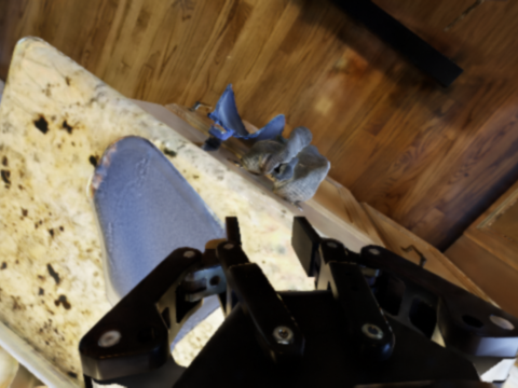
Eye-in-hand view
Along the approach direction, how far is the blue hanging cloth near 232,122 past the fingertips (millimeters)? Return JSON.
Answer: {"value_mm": 368}
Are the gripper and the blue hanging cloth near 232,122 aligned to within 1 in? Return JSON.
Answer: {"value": false}
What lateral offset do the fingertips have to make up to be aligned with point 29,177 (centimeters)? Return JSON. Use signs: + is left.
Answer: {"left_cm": 25.6}
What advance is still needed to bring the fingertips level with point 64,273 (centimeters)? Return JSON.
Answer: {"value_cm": 14.6}
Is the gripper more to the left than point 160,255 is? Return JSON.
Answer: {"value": false}
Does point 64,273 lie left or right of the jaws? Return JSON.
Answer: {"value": "left"}
